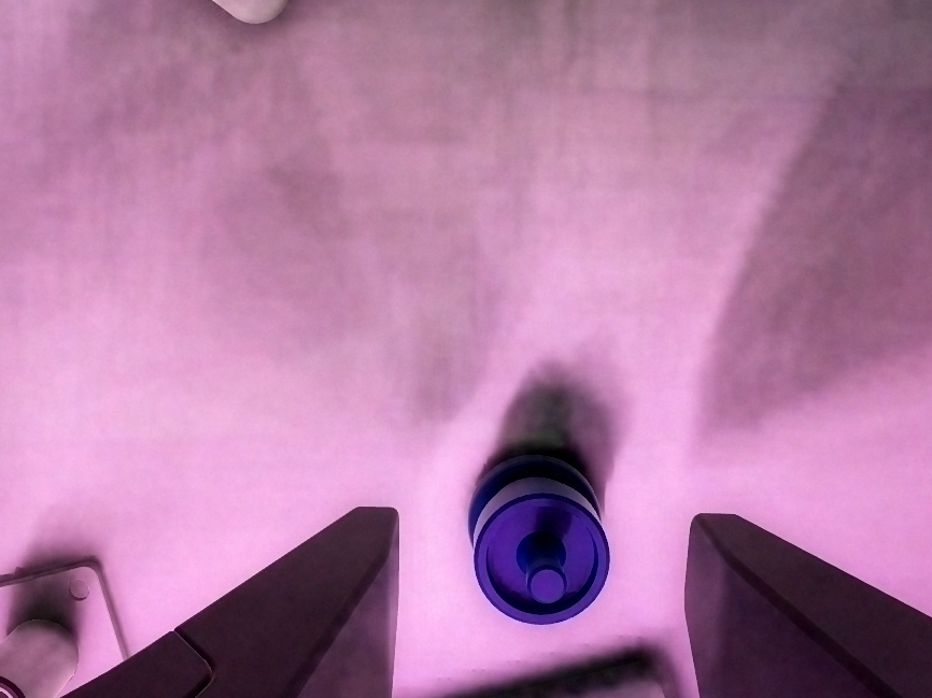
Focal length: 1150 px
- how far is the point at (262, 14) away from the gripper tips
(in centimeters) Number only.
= 6.2
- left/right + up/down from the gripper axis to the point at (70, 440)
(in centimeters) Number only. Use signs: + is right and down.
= [-5.1, -0.5]
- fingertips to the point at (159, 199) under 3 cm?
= no
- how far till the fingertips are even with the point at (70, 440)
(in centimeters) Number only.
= 1.8
